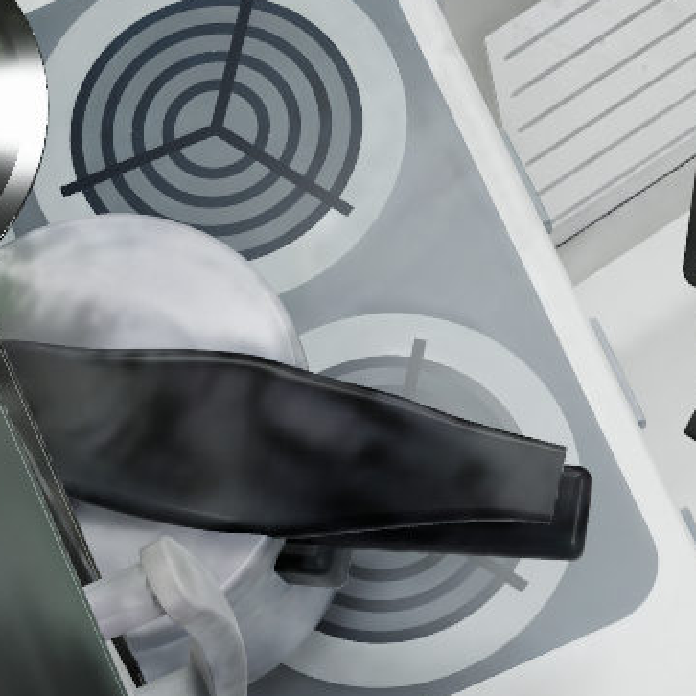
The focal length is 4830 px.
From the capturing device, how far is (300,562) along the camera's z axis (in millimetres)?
1356

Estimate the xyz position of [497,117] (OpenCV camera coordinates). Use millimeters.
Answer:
(54, -83, 1750)

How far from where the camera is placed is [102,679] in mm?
1038

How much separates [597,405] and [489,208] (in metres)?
0.07

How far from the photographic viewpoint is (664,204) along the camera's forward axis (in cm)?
190.9

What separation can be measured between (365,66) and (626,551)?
0.585 feet

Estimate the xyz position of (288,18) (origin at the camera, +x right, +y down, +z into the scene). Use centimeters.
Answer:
(-1.8, -10.2, 149.7)

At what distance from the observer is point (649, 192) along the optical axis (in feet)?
6.20

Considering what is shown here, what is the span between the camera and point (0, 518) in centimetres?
105.3

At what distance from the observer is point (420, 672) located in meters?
1.42

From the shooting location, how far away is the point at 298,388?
134.1 centimetres

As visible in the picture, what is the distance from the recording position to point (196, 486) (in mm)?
1335

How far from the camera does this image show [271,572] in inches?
53.49

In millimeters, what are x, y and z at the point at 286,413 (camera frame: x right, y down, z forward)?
(-17, 18, 1340)
